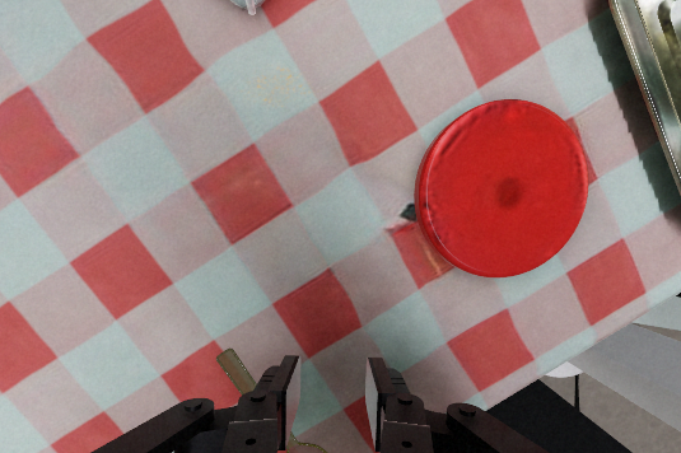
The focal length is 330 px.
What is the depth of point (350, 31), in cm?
17.5
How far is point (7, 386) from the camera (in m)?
0.20
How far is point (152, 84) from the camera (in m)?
0.17
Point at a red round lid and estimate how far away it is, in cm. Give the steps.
Location: (497, 194)
Edge pixels: (436, 254), (567, 123)
Size in pixels = √((567 − 436)² + (254 − 123)²) = 185 px
Actual size ≈ 9.8 cm
Depth = focal length × actual size / size in pixels = 330 × 9.8 / 185 = 17.5 cm
